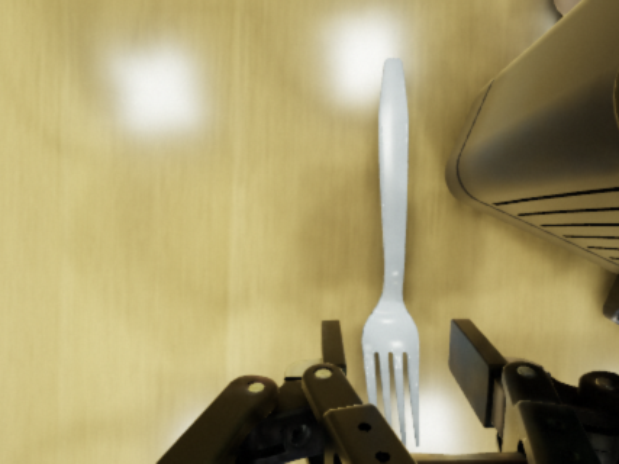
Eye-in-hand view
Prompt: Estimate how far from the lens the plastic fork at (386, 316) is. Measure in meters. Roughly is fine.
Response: Roughly 0.19 m from the viewpoint.

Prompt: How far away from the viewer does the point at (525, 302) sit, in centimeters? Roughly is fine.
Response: It's roughly 19 cm from the lens.

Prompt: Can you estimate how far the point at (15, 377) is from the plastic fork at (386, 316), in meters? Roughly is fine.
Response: That's roughly 0.17 m.

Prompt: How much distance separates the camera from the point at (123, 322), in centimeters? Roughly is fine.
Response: Depth: 19 cm.

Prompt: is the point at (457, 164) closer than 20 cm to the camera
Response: Yes

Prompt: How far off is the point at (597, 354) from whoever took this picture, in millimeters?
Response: About 187 mm.

